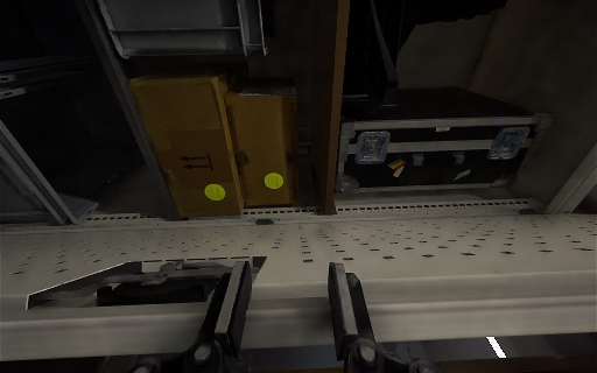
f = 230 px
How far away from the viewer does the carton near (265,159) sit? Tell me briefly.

Depth: 69.8 cm.

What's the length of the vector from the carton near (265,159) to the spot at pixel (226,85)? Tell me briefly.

~22.8 cm

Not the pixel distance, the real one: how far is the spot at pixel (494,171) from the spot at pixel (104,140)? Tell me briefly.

Approximately 173.4 cm.

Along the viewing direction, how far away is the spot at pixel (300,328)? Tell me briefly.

The camera is 11.3 cm from the spot at pixel (300,328).

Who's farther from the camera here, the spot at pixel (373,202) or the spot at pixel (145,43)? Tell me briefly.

Farther: the spot at pixel (373,202)

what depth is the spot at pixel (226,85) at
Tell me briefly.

Looks like 63.6 cm.

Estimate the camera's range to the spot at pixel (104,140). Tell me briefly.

Looks like 117.6 cm.

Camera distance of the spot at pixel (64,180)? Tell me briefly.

The spot at pixel (64,180) sits about 93.9 cm away.

